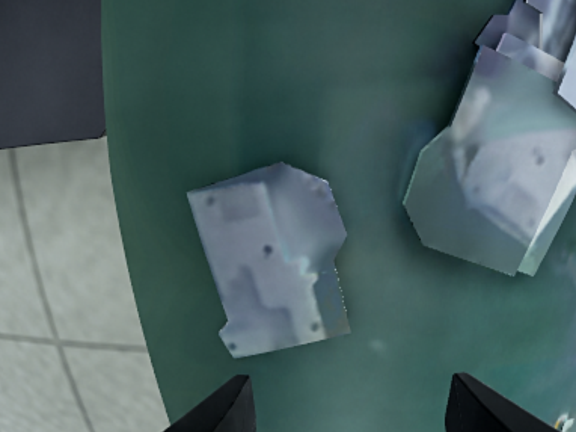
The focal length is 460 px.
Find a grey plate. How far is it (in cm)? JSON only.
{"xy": [257, 257], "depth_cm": 11.2}
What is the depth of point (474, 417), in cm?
6.8
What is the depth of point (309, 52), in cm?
10.0
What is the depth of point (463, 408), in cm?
7.5
